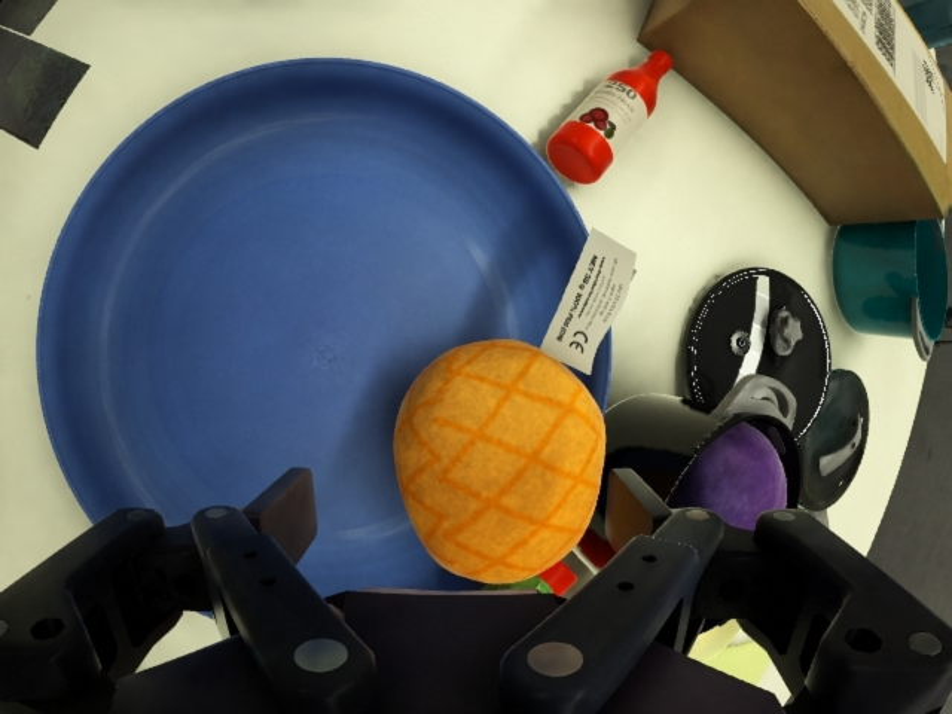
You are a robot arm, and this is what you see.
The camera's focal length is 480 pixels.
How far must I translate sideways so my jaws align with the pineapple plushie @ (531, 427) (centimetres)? 2.3 centimetres to the right.
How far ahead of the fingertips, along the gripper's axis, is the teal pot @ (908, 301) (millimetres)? Approximately 116 millimetres.
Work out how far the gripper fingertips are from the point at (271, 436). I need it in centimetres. Approximately 10.3 centimetres.
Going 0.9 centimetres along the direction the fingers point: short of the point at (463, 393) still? Yes.
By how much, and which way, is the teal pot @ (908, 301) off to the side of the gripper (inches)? 12.9 inches to the right.
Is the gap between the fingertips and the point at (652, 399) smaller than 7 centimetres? No.
